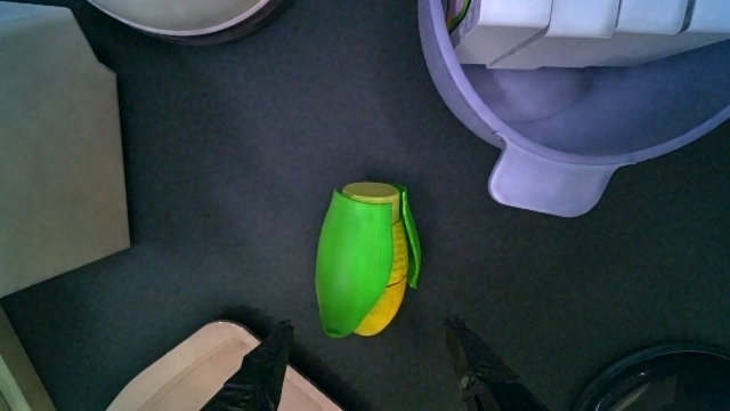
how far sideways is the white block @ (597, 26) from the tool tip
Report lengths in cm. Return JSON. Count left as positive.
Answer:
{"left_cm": -6.9}
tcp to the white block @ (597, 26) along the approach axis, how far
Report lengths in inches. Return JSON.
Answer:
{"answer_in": 1.5}
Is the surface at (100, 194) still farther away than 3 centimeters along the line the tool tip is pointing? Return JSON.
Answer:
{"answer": true}
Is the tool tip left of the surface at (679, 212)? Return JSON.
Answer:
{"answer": true}
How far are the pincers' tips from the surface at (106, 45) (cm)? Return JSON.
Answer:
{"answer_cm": 18.2}
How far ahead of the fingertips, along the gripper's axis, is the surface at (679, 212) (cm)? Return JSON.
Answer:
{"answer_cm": 5.5}
